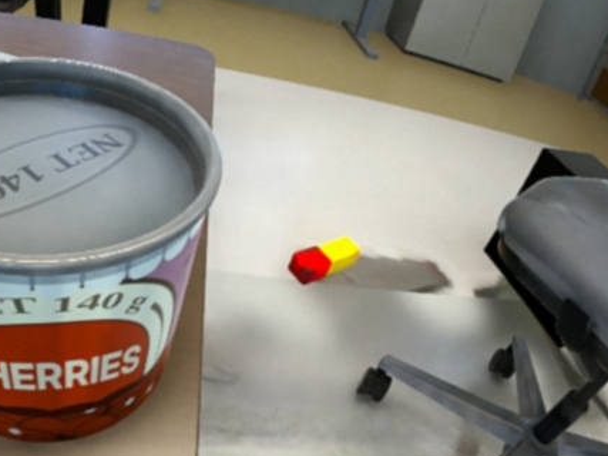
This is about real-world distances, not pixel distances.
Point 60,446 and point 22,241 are 50 millimetres apart.
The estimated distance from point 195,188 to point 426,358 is 1141 millimetres.
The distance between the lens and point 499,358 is 1133 millimetres.
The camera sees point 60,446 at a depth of 90 millimetres.
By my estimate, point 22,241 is 68 millimetres from the camera.
